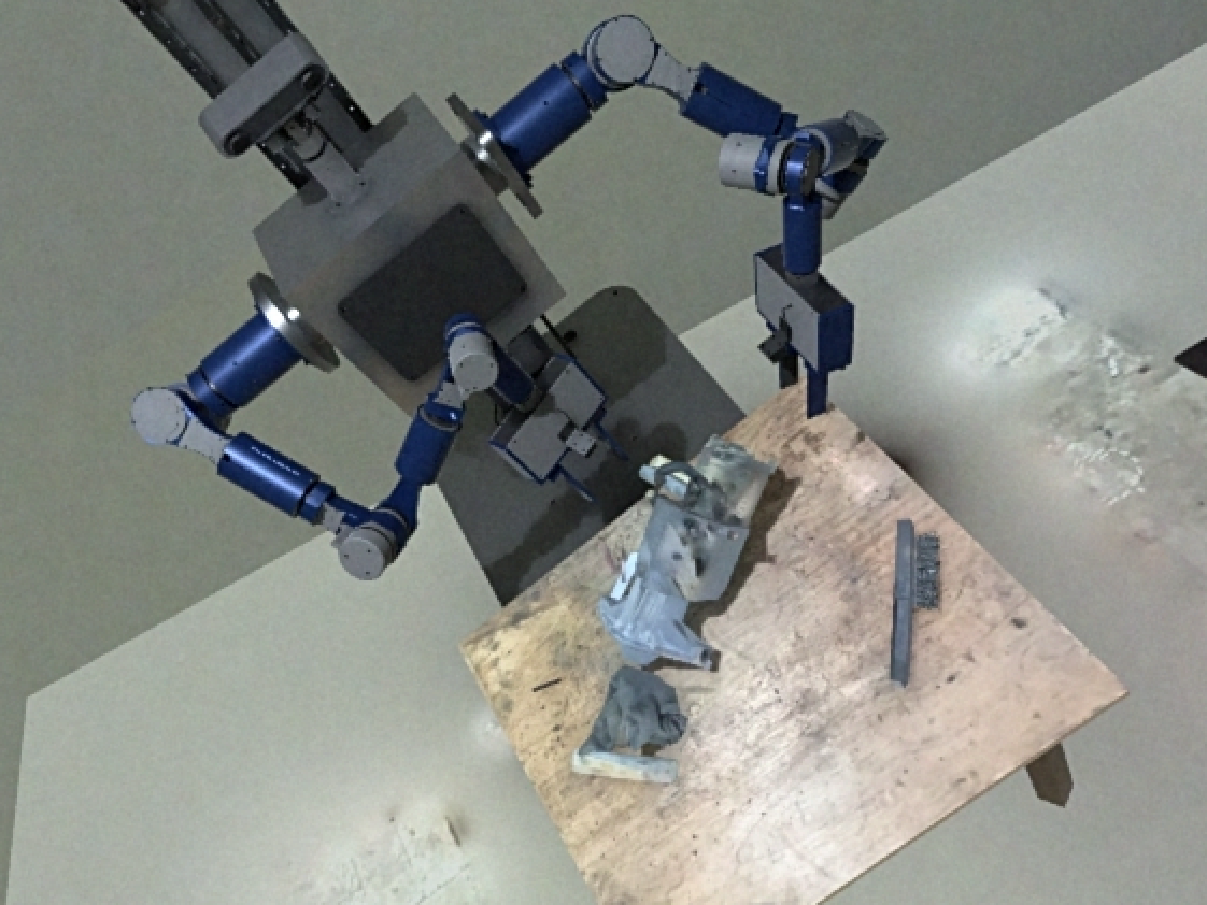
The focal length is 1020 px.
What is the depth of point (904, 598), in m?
1.256
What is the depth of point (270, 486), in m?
1.298
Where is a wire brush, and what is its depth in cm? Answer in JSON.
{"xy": [909, 572], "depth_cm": 126.9}
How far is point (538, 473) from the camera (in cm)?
136.5
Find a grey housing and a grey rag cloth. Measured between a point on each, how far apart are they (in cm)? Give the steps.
Grey housing: at (674, 534), depth ≈ 127.5 cm
Grey rag cloth: at (633, 712), depth ≈ 134.6 cm
Offset across the image ≈ 23.8 cm
Depth offset = 134.6 - 127.5 = 7.1 cm
Distance = sqrt(offset across the image^2 + depth offset^2) = sqrt(23.8^2 + 7.1^2) = 24.8 cm
